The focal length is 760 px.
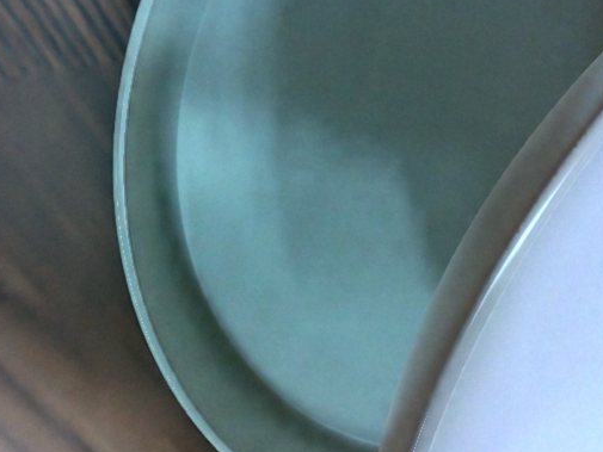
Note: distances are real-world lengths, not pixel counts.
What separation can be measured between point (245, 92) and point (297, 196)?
25 millimetres

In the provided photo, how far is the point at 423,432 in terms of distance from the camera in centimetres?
7.3

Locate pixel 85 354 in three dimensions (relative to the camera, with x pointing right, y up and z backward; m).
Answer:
(-0.047, -0.028, -0.164)

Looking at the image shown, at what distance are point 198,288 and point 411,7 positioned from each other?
0.07 metres

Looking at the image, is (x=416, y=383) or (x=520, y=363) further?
(x=520, y=363)

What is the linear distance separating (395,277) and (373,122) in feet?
0.12

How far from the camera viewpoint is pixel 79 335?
0.16 metres

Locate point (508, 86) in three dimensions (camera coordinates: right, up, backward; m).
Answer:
(0.047, 0.031, -0.172)

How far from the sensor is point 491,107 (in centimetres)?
17.2

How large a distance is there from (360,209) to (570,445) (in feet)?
0.25

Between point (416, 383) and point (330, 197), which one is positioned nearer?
point (416, 383)

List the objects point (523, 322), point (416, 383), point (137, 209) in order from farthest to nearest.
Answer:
point (137, 209), point (523, 322), point (416, 383)

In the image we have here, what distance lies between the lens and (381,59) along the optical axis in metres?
0.16

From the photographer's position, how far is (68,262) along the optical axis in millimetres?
157

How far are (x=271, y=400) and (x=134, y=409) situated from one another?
0.103 ft

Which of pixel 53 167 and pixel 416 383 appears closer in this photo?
pixel 416 383

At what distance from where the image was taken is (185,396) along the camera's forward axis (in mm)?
147

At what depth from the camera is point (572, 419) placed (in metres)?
0.10

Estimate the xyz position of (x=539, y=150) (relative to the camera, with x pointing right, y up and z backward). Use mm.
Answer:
(24, 7, -76)

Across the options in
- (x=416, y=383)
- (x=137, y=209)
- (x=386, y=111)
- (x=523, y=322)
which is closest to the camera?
(x=416, y=383)

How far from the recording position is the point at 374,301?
17.7 centimetres

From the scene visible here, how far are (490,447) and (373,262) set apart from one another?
76 millimetres

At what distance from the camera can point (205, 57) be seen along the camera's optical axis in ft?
0.49
